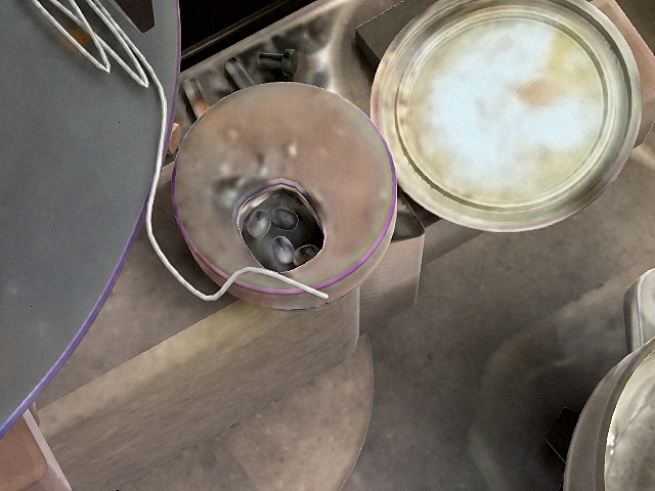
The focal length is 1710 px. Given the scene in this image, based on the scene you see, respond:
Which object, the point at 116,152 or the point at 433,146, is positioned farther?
the point at 433,146

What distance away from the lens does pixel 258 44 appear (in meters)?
0.70

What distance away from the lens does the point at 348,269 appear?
484 millimetres

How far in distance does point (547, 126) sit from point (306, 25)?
16.9 centimetres

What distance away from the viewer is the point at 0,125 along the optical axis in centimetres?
46.1

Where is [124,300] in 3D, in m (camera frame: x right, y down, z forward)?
(-0.062, 0.017, 0.517)

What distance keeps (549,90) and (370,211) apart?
0.342 ft

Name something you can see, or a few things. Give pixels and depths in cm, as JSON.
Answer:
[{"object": "loose bolt", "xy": [193, 82], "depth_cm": 68.3}, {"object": "bent silver wire", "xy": [108, 18], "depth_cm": 46.7}]

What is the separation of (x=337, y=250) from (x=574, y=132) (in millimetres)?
113

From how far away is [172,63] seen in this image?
46.4cm

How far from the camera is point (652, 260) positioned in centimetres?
66.5

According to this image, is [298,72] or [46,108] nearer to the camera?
[46,108]

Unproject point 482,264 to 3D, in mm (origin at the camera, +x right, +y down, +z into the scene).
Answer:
(61, 7, 666)

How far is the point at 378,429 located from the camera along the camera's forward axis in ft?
2.12

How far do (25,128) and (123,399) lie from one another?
0.10 m

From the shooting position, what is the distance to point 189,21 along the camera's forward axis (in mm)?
1006

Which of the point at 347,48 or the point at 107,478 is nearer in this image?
the point at 107,478

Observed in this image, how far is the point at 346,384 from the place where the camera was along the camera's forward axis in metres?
0.63
